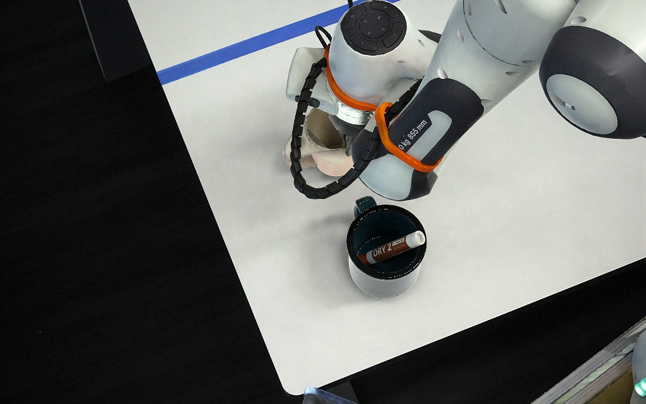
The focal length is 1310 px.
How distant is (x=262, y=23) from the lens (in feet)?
6.289

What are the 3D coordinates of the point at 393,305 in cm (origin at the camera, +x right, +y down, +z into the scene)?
(9.5, 13.8, 174.3)

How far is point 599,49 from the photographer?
3.349 ft

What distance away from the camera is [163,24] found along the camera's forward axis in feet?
6.290

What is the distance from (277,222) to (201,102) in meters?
0.216

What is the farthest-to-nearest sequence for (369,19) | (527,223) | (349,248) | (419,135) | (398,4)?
(398,4) → (527,223) → (349,248) → (369,19) → (419,135)

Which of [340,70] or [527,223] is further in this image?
[527,223]

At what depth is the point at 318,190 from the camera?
1.400 metres

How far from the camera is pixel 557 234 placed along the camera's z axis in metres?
1.782

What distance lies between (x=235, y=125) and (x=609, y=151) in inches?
20.72

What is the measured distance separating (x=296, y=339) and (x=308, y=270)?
0.324 feet

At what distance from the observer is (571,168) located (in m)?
1.821

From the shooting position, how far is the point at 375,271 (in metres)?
1.664

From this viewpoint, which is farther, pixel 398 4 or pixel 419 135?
pixel 398 4

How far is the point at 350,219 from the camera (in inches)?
70.57

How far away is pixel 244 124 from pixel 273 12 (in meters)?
0.187

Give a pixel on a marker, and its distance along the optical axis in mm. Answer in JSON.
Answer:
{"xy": [406, 244], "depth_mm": 1673}

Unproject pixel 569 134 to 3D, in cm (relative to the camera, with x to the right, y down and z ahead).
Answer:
(34.7, -9.5, 184.1)
